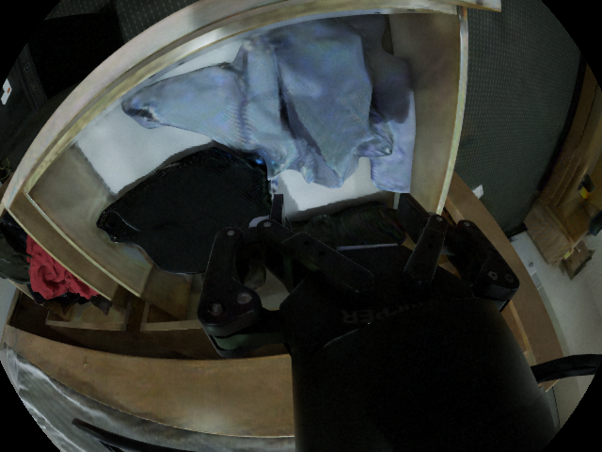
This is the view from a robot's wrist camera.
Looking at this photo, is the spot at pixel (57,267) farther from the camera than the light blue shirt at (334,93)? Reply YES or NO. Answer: YES
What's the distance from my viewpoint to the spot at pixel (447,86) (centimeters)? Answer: Approx. 18 centimetres
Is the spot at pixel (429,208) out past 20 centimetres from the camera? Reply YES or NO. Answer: YES
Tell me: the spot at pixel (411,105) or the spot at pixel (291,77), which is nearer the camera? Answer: The spot at pixel (291,77)
